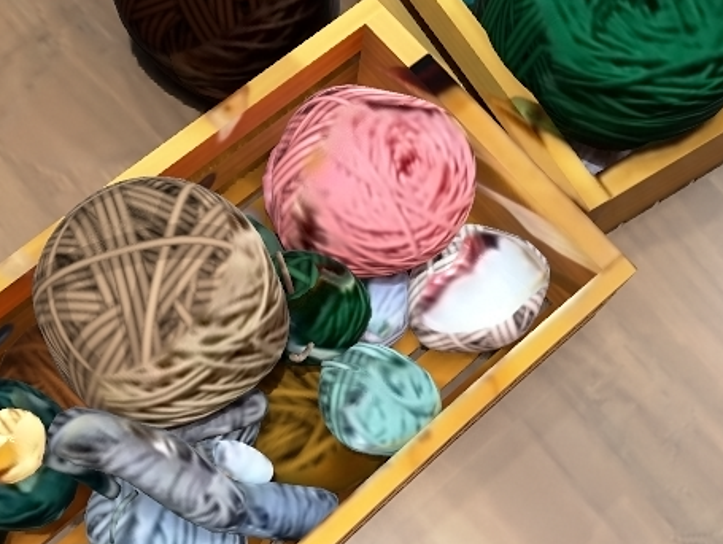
Prompt: Could you estimate how far the point at (577, 199) is from the camera, in inches? A rough figure will do. Format: JSON
Response: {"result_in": 25}

Prompt: Need depth of the point at (278, 105) from the camera. In inches, please. A rough figure will do. Format: JSON
Response: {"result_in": 26}

Prompt: Not the pixel distance, the real one: how far is the point at (577, 199) from the point at (328, 58), in inches? A rough figure will do. Format: JSON
Response: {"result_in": 6}

Prompt: Estimate how far from the lens the point at (328, 58) is. In inches, please. A rough figure will do. Format: JSON
Response: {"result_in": 26}

